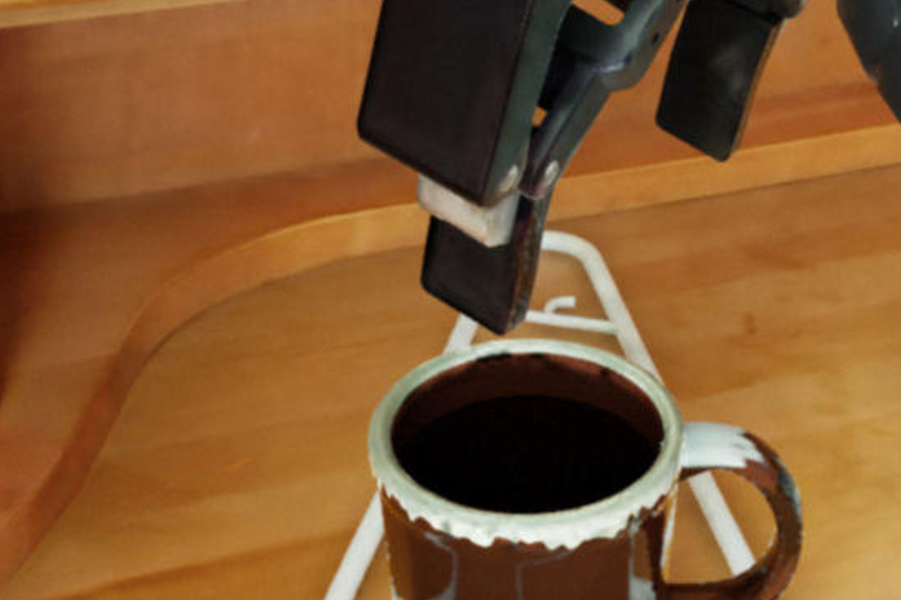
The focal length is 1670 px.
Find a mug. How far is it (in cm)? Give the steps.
Position in the image: (536, 590)
Edge pixels: (388, 567), (801, 503)
Size in pixels = sqrt((801 - 388)**2 + (567 - 503)**2) = 418 px
Actual size ~ 10.2 cm
Distance = focal length * actual size / size in pixels = 1670 * 10.2 / 418 = 40.8 cm
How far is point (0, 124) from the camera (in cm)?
57.8
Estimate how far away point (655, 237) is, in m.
0.642
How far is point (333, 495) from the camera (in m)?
0.510
